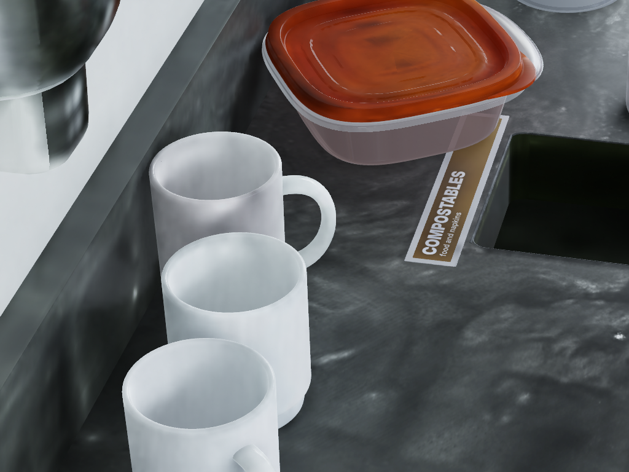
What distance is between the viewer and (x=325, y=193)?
4.339 ft

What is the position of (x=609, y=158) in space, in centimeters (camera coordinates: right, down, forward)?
(19.7, -5.2, 148.9)

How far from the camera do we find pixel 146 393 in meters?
1.164

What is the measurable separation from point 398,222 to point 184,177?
0.151m

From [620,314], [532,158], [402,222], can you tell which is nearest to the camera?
[620,314]

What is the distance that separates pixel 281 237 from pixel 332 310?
5.5 centimetres

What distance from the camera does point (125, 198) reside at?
1.284m

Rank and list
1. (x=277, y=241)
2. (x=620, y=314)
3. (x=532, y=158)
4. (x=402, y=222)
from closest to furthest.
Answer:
(x=277, y=241) < (x=620, y=314) < (x=402, y=222) < (x=532, y=158)

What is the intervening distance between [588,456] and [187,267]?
245 mm

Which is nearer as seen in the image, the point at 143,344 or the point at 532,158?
the point at 143,344

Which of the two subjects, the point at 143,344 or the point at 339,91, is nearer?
the point at 143,344

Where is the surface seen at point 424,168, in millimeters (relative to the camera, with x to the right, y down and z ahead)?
(72, -44, 1464)

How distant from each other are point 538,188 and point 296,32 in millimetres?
196

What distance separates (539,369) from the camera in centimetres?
128.3

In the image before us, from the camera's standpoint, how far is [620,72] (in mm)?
1556

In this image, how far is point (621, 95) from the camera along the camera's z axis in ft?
5.019

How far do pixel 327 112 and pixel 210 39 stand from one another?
3.47 inches

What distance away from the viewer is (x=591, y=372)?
4.194 feet

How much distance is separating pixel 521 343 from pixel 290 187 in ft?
0.538

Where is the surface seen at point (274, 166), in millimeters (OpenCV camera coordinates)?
(-23, -41, 1314)

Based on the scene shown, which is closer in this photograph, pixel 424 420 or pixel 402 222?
pixel 424 420

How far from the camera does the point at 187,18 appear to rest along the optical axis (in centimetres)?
143.4

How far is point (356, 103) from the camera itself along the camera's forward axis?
4.675ft
